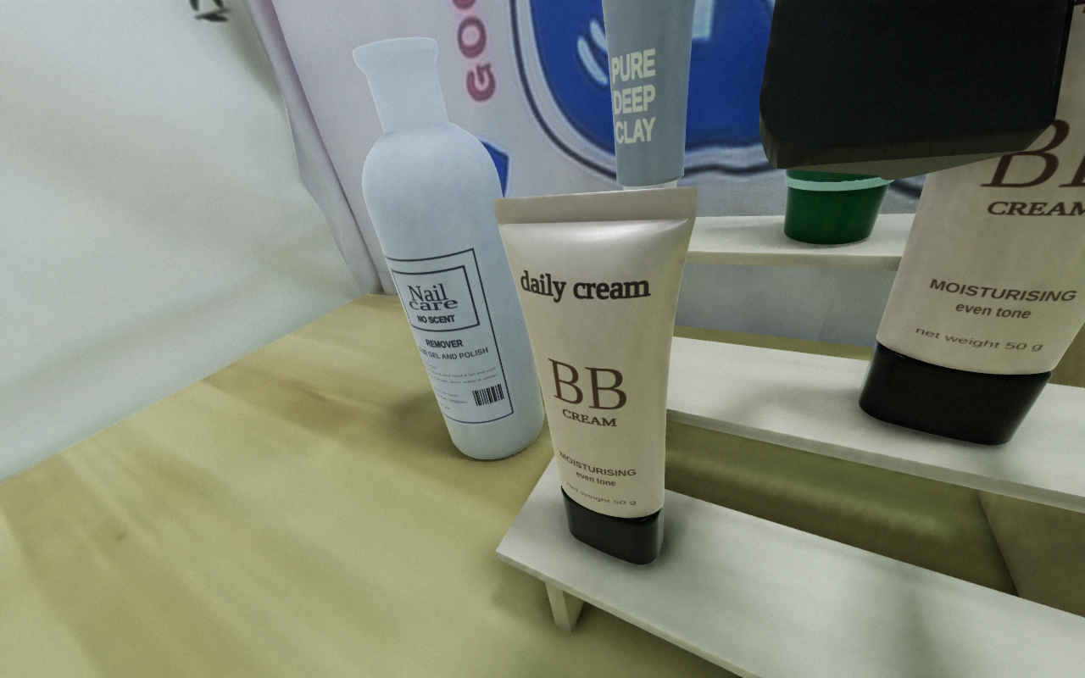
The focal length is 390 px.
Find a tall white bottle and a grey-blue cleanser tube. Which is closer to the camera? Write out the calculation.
Tall white bottle: at (475, 363), depth ≈ 20.0 cm
Grey-blue cleanser tube: at (650, 114), depth ≈ 15.5 cm
Compare the depths: 15.5 < 20.0
Closer to the camera: grey-blue cleanser tube
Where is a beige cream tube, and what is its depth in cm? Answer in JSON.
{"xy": [585, 325], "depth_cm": 8.9}
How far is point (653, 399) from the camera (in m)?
0.098
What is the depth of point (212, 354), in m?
0.393
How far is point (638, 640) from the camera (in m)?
0.150
